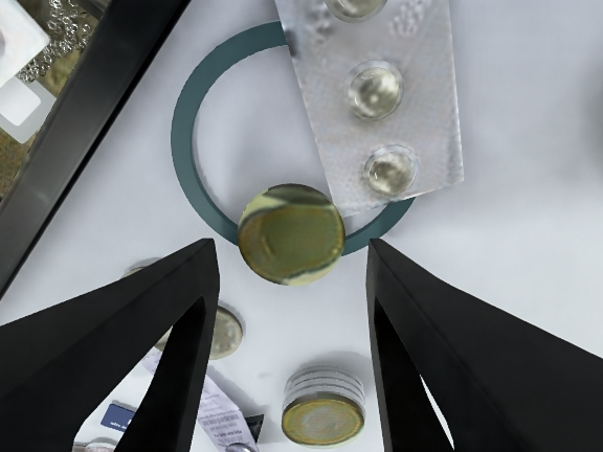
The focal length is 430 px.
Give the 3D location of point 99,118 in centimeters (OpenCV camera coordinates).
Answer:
(-2.9, -1.6, 6.5)

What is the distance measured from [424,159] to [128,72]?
64mm

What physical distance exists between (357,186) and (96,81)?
60 millimetres

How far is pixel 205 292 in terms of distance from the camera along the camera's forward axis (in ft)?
0.314

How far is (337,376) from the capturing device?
0.138 meters

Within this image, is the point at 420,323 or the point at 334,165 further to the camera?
the point at 334,165

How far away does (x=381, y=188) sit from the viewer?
99mm

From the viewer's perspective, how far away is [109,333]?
0.055 meters

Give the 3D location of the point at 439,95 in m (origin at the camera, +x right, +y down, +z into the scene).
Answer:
(0.029, -0.027, 0.090)

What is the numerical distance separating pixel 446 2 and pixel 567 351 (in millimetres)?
66

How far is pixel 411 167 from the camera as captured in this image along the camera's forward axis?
96 mm

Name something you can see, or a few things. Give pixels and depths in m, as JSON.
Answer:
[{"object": "thin silver chain", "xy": [36, 65], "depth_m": 0.086}, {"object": "teal flat ring", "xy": [196, 83], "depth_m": 0.092}, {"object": "silver strip", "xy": [406, 95], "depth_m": 0.090}, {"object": "olive disc", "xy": [286, 217], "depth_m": 0.107}]

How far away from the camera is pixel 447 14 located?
3.21 inches

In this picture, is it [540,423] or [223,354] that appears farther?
[223,354]

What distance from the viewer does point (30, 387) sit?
0.041 metres

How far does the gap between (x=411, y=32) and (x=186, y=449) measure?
9.2 cm

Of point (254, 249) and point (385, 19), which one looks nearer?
point (385, 19)

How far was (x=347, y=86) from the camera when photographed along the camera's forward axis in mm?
89
